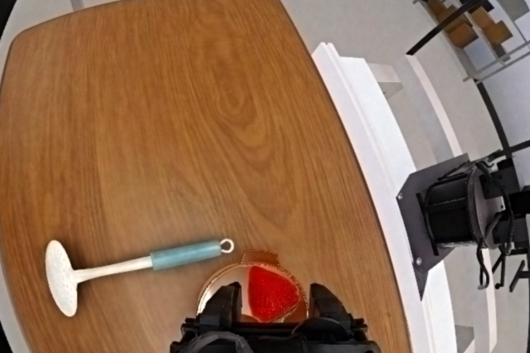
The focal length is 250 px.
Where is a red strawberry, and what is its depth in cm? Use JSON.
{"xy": [277, 298], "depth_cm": 16.3}
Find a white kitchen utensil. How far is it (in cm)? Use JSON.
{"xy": [65, 285], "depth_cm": 12.9}
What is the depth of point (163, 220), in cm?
19.5
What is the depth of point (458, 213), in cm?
23.0
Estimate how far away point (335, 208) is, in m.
0.26
